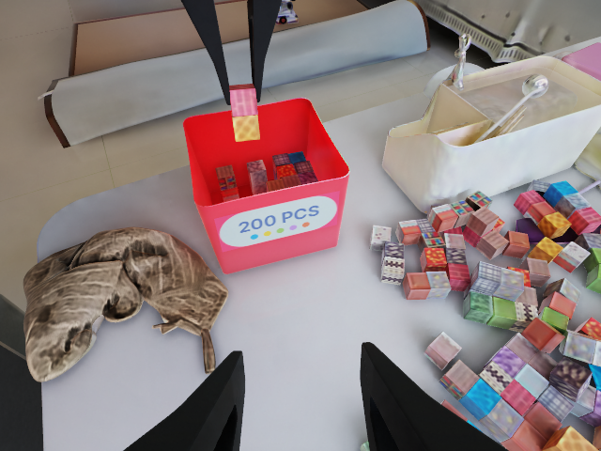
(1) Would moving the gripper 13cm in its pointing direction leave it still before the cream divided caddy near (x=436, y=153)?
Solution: Yes
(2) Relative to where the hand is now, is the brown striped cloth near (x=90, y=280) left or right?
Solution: Left
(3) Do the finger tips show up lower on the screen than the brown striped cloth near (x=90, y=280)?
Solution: Yes
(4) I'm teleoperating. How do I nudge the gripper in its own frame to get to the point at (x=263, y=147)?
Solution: Left: 4.3cm / up: 0.1cm / forward: 35.7cm
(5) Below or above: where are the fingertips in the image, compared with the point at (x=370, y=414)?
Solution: Above
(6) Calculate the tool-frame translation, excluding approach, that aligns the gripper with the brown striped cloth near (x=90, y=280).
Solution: Left: 19.6cm / down: 9.6cm
